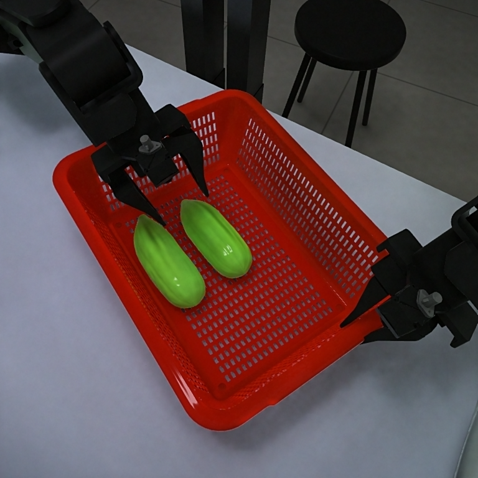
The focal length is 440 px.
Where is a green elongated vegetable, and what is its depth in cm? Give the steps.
Pixel: (185, 294)
Opposite edges: (148, 275), (182, 249)
Apparent size = sqrt((182 - 148)^2 + (275 - 249)^2) = 43 px
Real size ≈ 4.9 cm
Depth = focal length * real size / apparent size = 440 * 4.9 / 43 = 50.1 cm
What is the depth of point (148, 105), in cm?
43.2
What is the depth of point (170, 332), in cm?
48.9
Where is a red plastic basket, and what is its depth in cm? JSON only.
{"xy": [305, 356], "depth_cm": 40.3}
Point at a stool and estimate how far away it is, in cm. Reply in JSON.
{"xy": [363, 25], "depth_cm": 126.5}
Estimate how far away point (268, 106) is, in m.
1.73
